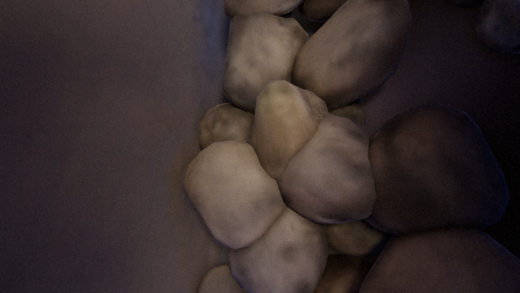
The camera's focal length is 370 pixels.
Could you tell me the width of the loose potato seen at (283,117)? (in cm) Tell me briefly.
Probably around 2.9 centimetres.
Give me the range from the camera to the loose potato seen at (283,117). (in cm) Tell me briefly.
Looks like 15.6 centimetres.
